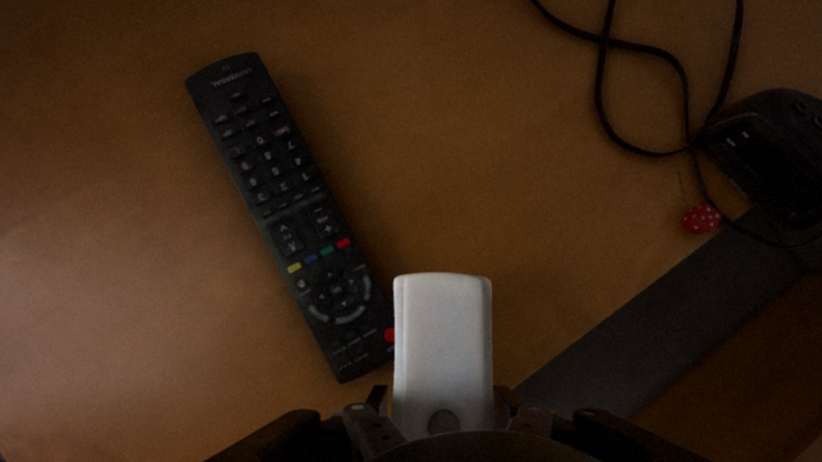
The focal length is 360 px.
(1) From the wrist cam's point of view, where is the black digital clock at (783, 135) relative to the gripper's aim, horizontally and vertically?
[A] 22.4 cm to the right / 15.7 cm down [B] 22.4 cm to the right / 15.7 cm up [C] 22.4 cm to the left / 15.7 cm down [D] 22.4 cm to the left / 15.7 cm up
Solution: [B]
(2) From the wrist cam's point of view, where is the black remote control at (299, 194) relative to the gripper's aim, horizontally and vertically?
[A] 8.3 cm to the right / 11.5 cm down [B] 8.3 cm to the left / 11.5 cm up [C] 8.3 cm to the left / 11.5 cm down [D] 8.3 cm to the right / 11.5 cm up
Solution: [B]
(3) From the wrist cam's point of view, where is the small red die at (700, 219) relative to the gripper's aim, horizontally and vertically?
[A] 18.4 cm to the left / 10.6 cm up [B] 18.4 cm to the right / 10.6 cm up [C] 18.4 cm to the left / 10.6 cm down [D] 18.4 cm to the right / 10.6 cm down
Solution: [B]
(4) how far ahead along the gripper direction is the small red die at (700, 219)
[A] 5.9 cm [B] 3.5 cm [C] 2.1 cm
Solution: [A]
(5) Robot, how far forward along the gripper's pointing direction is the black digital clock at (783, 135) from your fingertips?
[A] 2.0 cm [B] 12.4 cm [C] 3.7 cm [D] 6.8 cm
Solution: [C]
